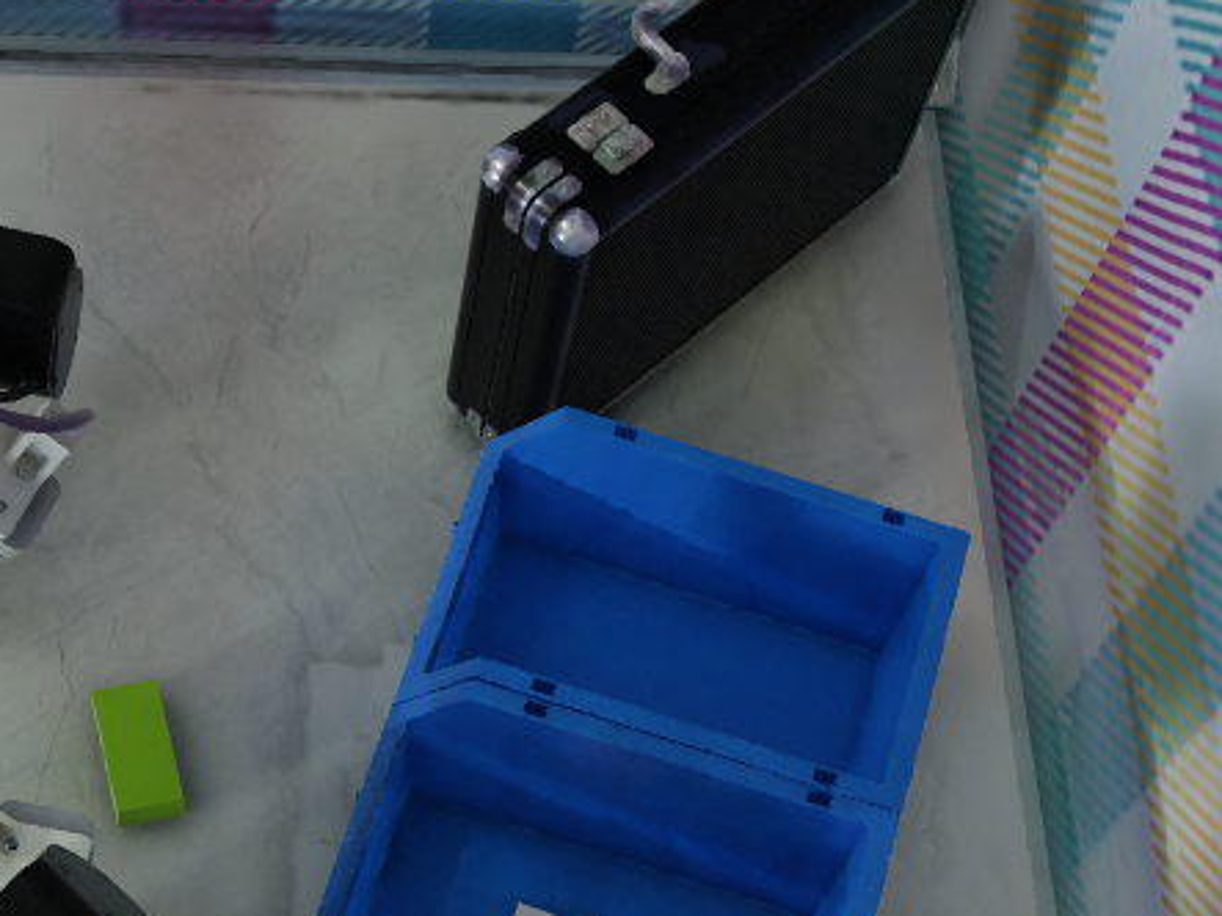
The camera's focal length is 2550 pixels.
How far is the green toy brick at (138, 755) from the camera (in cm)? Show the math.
Actual size ≈ 6.8 cm
Opposite edges: (123, 684), (153, 821)
Size in the image = √((153 − 123)² + (821 − 684)²) = 140 px
Distance from the camera = focal length × actual size / size in the image = 2550 × 6.8 / 140 = 123.9 cm
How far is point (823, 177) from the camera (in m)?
1.310
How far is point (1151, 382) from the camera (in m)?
1.189
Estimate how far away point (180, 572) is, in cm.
127.1
